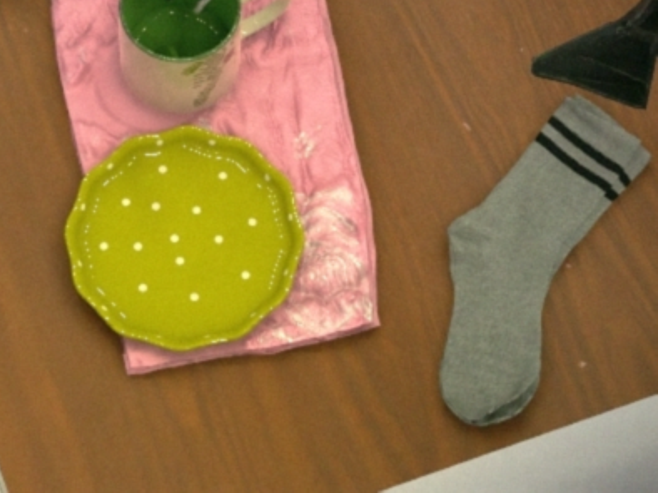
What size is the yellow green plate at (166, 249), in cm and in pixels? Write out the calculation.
Physical size ~ 19.6 cm
Edge pixels: (70, 264), (298, 212)
Size in pixels = sqrt((298 - 70)**2 + (264 - 212)**2) = 234 px
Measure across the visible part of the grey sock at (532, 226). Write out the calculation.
Physical size ~ 29.6 cm
Edge pixels: (445, 403), (593, 103)
Size in pixels = sqrt((593 - 445)**2 + (403 - 103)**2) = 335 px
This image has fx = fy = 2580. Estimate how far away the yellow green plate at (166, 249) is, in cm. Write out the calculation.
Depth = focal length * physical size / size in pixels = 2580 * 19.6 / 234 = 216.1 cm
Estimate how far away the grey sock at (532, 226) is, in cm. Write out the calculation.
Depth = focal length * physical size / size in pixels = 2580 * 29.6 / 335 = 228.0 cm
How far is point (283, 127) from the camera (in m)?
2.216
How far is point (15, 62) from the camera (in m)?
2.247
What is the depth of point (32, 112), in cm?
222.9
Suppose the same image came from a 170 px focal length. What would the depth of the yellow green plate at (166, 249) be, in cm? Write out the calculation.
Depth = focal length * physical size / size in pixels = 170 * 19.6 / 234 = 14.2 cm
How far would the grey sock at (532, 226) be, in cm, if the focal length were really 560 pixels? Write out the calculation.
Depth = focal length * physical size / size in pixels = 560 * 29.6 / 335 = 49.5 cm
